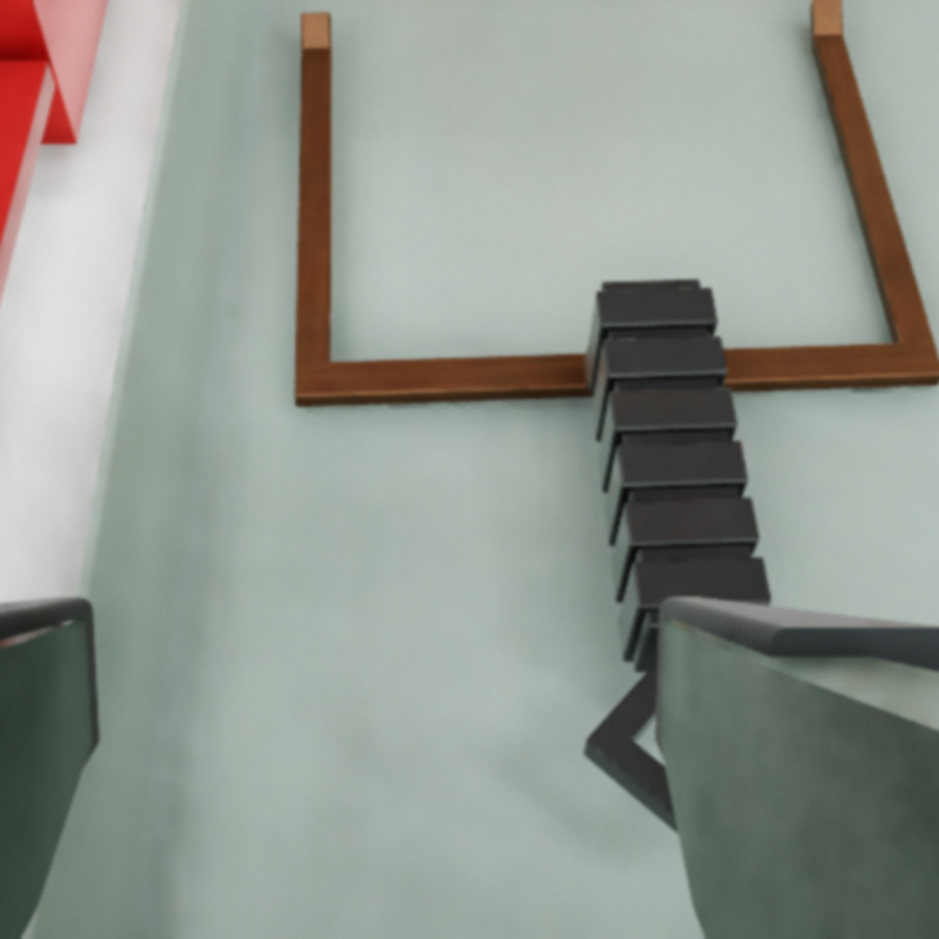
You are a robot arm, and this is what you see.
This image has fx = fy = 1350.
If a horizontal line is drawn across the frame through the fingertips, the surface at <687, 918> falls below it.
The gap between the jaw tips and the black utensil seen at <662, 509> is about 5.3 centimeters.
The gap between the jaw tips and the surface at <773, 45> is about 17.1 centimeters.
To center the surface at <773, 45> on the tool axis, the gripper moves 6.2 centimeters to the right and 6.5 centimeters up.
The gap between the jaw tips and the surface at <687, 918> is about 6.9 centimeters.
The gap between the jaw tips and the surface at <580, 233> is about 12.3 centimeters.
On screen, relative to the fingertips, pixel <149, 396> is higher.
